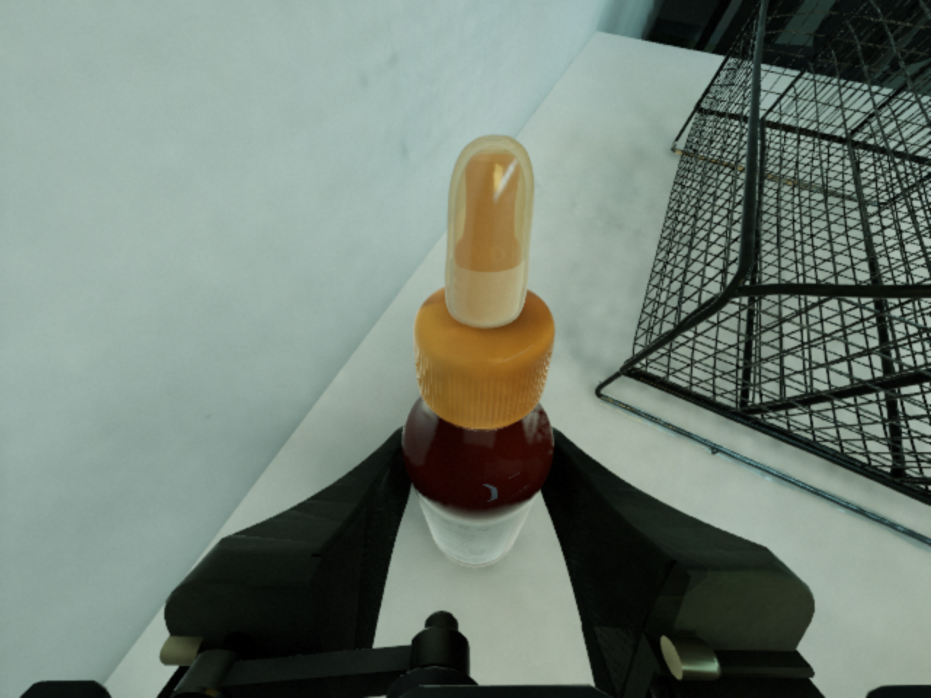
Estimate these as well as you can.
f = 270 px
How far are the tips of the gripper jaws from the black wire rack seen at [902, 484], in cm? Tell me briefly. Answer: The black wire rack seen at [902, 484] is located 21.8 centimetres from the end effector's fingertips.
